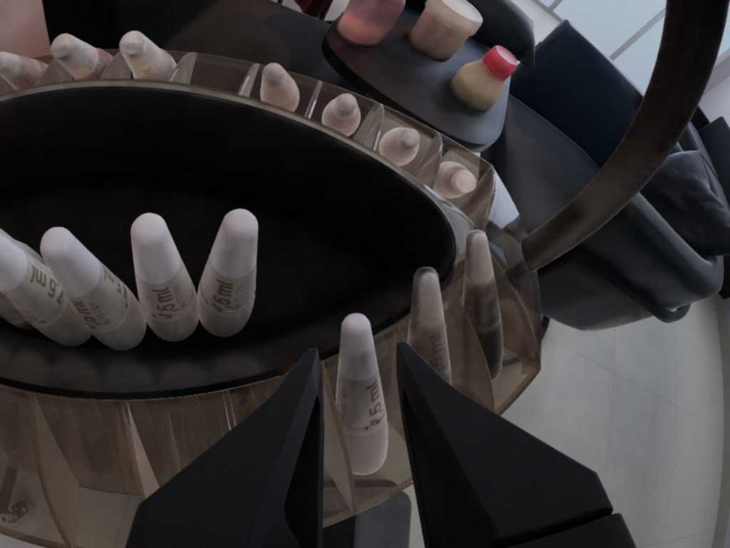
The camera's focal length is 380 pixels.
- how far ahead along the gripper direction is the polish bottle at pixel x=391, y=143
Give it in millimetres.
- 93mm
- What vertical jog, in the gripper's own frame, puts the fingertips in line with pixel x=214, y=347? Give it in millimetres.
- down by 22mm
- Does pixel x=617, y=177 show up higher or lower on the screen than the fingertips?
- higher
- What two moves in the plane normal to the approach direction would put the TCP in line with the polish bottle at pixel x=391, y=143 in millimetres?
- right by 21mm and up by 49mm
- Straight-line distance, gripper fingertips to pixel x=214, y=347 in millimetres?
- 72mm
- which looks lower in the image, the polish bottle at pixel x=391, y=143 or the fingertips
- the fingertips
